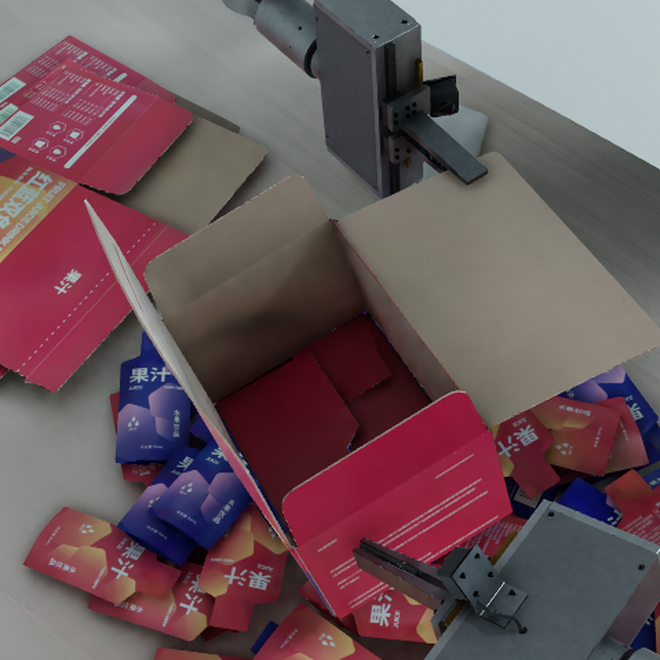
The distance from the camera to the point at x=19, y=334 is one hundred twenty-four centimetres.
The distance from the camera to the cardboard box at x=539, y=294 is ninety-five centimetres.
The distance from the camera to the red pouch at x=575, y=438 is one hundred ten centimetres.
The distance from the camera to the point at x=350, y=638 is one hundred one centimetres.
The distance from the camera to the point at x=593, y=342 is ninety-two centimetres.
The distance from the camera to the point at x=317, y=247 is one hundred two centimetres.
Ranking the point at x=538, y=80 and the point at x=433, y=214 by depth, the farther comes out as the point at x=538, y=80.
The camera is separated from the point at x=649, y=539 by one hundred four centimetres.
